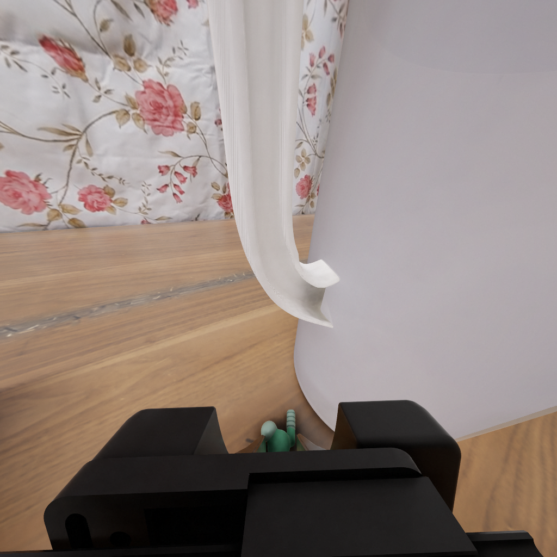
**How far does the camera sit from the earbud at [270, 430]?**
That's 5.0 inches.

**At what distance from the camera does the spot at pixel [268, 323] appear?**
Roughly 8.7 inches from the viewpoint.

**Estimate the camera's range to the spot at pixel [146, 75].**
Approximately 12.7 inches.

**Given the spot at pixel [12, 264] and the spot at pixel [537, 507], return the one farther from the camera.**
The spot at pixel [12, 264] is the more distant one.

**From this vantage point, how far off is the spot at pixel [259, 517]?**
1.0 inches or so.

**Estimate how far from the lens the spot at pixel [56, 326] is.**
It's 7.4 inches away.

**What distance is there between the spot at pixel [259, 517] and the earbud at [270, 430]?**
Approximately 4.9 inches.

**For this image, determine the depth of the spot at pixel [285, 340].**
It's 8.0 inches away.

